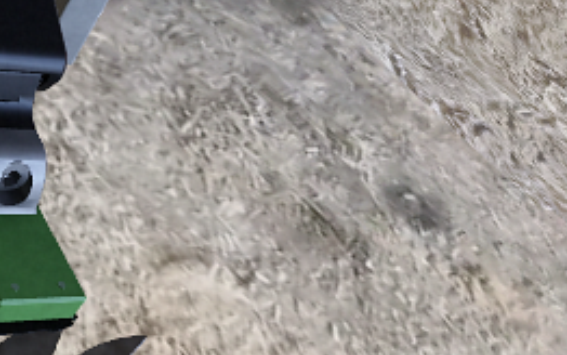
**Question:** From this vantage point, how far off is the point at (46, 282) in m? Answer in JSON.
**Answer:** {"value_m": 0.328}

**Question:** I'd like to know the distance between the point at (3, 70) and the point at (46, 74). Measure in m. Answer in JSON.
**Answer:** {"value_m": 0.013}

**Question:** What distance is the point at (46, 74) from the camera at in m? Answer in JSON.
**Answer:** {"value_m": 0.340}

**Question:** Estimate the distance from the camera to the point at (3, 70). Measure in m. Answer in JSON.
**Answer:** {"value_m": 0.330}

